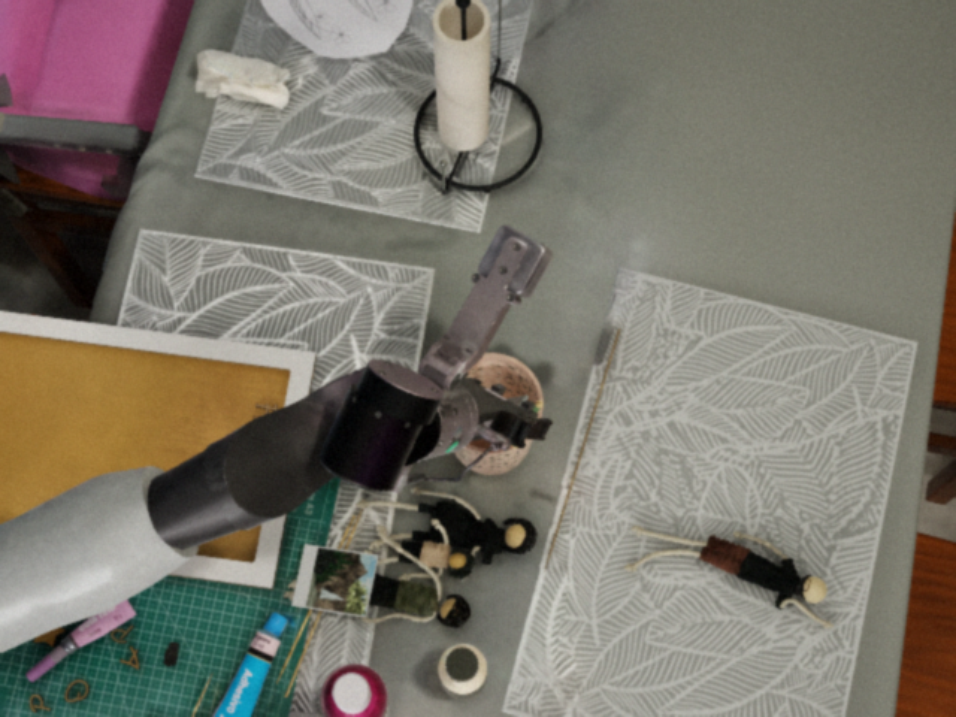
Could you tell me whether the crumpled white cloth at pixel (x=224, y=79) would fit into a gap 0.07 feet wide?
nope
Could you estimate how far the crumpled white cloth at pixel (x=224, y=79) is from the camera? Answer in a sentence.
The camera sees the crumpled white cloth at pixel (x=224, y=79) at a depth of 5.1 feet.
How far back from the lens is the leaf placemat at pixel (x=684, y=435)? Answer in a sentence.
The leaf placemat at pixel (x=684, y=435) sits 4.7 feet from the camera.
